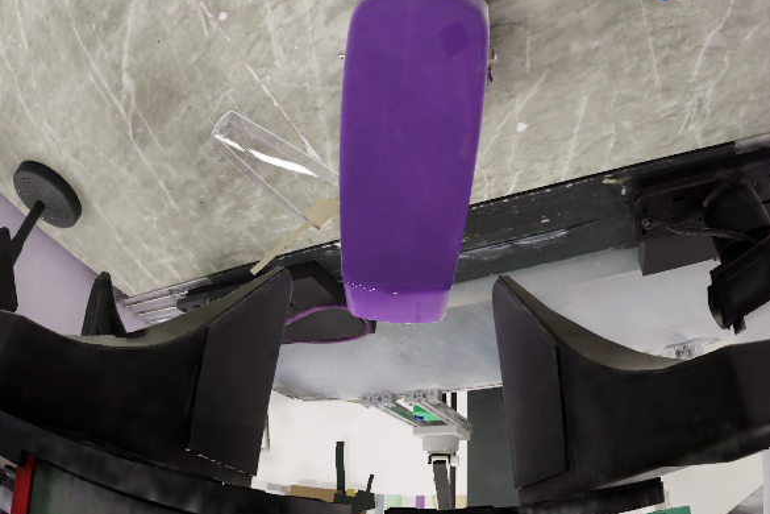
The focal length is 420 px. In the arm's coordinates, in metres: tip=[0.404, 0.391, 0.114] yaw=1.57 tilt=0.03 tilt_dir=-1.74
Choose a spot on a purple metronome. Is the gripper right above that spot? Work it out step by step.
Purple metronome: pixel (428, 160)
Spot straight below the gripper: (414, 35)
Gap right in the image ≈ 0.012 m
Gap up in the image ≈ 0.010 m, ignoring height (the point only appears below the landing spot because of the viewpoint)
Image right, in the arm's axes = (cos(yaw), sin(yaw)) = (cos(1.57), sin(1.57)) = (0.001, 1.000)
Image up, in the arm's axes = (-sin(yaw), cos(yaw)) = (-1.000, 0.001)
Move = gap right × image right + gap up × image up = 0.012 × (0.001, 1.000) + 0.010 × (-1.000, 0.001) = (-0.010, 0.012) m
Goal = tip + move = (0.404, 0.391) + (-0.010, 0.012) = (0.394, 0.403) m
Length of the move = √((-0.010)² + 0.012²) = 0.016 m
Lined up (within 0.02 m)? 0.016 < 0.02, so yes
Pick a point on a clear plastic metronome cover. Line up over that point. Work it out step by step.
Clear plastic metronome cover: pixel (299, 175)
Spot straight below the gripper: (414, 35)
Gap right in the image ≈ -0.097 m
Gap up in the image ≈ -0.125 m
Image right, in the arm's axes = (cos(yaw), sin(yaw)) = (cos(1.57), sin(1.57)) = (0.001, 1.000)
Image up, in the arm's axes = (-sin(yaw), cos(yaw)) = (-1.000, 0.001)
Move = gap right × image right + gap up × image up = -0.097 × (0.001, 1.000) + (-0.125) × (-1.000, 0.001) = (0.125, -0.097) m
Goal = tip + move = (0.404, 0.391) + (0.125, -0.097) = (0.529, 0.294) m
Length of the move = √(0.125² + (-0.097)²) = 0.158 m
Lined up to begin with (within 0.02 m)? 0.158 ≥ 0.02, so no
